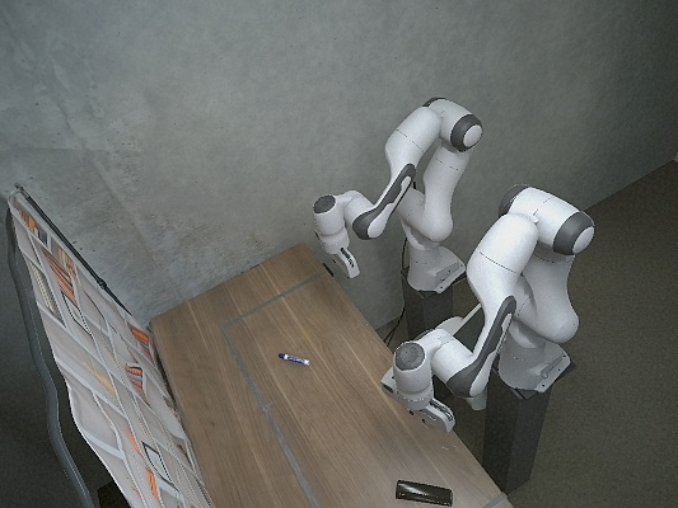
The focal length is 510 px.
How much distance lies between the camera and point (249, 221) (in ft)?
6.763

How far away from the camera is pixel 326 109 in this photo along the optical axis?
1.940 m

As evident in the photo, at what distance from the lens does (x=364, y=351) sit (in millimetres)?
1819

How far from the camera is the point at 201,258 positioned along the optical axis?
6.717ft

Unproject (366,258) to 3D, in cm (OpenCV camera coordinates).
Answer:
(13.7, 2.2, 253.8)

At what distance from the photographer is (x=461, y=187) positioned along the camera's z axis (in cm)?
257.8

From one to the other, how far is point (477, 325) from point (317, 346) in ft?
1.995

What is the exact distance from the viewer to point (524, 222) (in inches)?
43.87

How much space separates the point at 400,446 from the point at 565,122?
1952mm

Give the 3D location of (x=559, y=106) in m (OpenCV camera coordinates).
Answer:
(1.088, -0.734, 2.588)

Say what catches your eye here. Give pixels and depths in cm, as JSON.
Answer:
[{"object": "black stapler", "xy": [416, 492], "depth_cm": 141.4}]

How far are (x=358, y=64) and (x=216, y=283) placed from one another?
105.2 cm

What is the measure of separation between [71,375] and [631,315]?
2700 mm

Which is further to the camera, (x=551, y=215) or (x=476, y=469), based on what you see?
(x=476, y=469)

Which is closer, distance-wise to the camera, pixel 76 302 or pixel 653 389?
pixel 76 302

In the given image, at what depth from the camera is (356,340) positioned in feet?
6.084

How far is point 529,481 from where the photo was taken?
225.3cm

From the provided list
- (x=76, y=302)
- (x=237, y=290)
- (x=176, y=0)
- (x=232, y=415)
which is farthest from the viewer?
(x=237, y=290)
